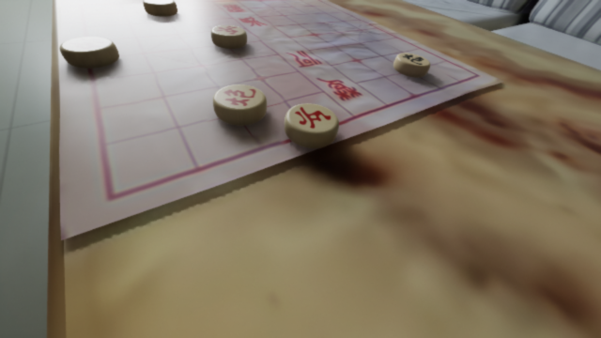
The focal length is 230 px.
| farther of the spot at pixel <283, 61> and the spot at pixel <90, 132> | spot at pixel <283, 61> |
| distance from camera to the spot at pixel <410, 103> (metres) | 0.257 |
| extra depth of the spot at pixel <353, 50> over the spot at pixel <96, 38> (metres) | 0.105 |
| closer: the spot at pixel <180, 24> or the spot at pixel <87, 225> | spot at pixel <87, 225> |
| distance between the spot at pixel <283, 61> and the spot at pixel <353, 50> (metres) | 0.124 |
